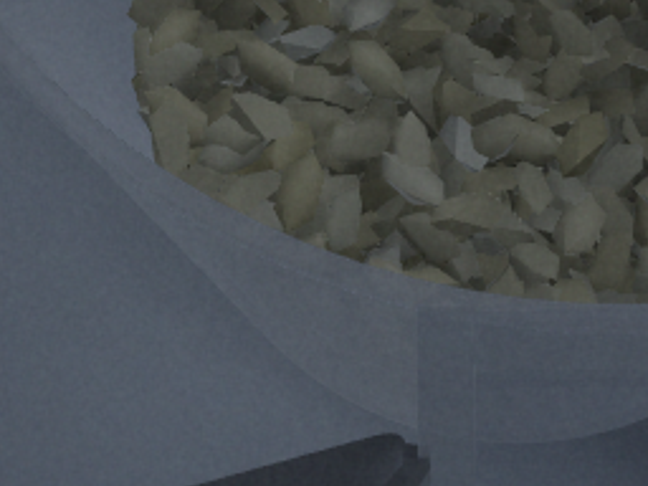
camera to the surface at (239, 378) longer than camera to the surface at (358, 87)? Yes
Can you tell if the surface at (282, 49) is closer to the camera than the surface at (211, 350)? Yes
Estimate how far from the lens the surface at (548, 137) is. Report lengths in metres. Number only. 0.126
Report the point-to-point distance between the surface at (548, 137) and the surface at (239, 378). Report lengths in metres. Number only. 0.142
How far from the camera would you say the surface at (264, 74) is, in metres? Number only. 0.128
